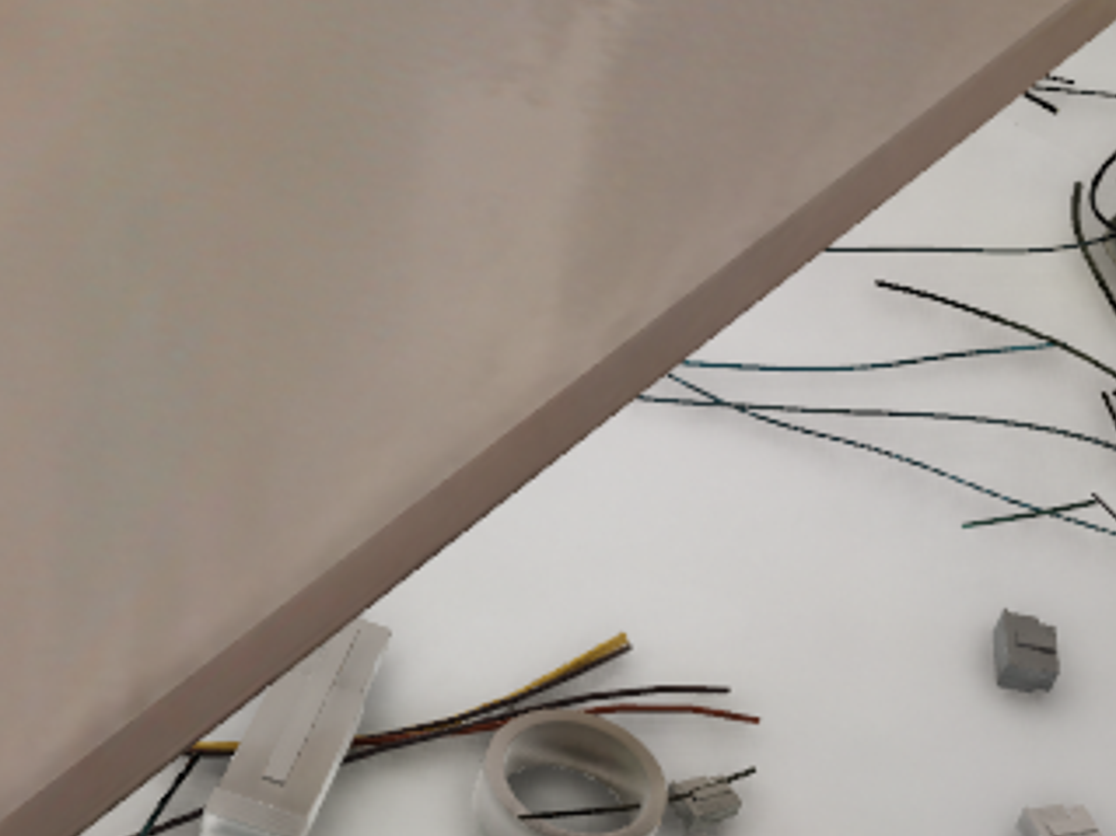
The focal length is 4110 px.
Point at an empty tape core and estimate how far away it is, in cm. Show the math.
Position in the image: (638, 778)
Endpoints: (479, 770), (656, 829)
Span in the image = √((656 − 479)² + (829 − 770)²) = 187 px
Physical span ≈ 4.4 cm
Depth = focal length × physical span / span in the image = 4110 × 4.4 / 187 = 96.7 cm
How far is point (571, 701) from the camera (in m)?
1.015
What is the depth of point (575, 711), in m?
0.996
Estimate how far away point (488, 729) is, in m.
1.004
